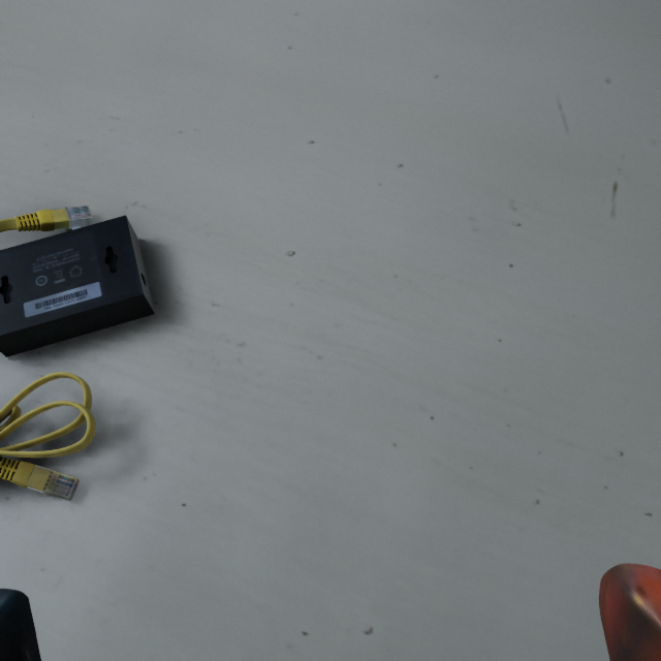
* **3D distance between the yellow ethernet cable at (70,449) and the spot at pixel (218,296):** 11.3 centimetres
* **depth of the black network box at (100,263):** 39.9 centimetres
* **the spot at pixel (143,212) → the black network box at (100,263) length:** 5.5 centimetres
* **camera depth of the spot at pixel (315,515):** 35.7 centimetres
* **the spot at pixel (227,135) to the spot at pixel (527,541) dist:** 29.0 centimetres
* **the spot at pixel (440,531) distance to camera:** 35.1 centimetres
* **depth of the yellow ethernet cable at (70,449):** 35.4 centimetres
